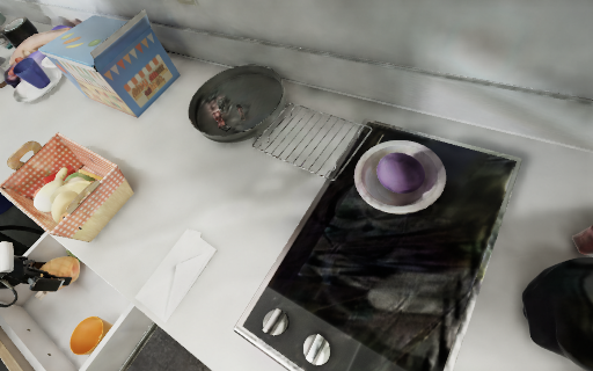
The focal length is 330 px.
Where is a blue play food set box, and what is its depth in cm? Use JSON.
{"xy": [111, 55], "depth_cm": 81.2}
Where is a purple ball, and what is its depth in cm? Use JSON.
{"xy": [392, 169], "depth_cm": 56.9}
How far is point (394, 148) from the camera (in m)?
0.63
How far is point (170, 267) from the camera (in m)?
0.64
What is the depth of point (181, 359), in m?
1.40
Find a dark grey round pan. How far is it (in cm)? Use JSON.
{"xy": [257, 91], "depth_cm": 86.7}
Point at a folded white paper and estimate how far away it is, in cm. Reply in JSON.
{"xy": [188, 260], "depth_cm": 63.3}
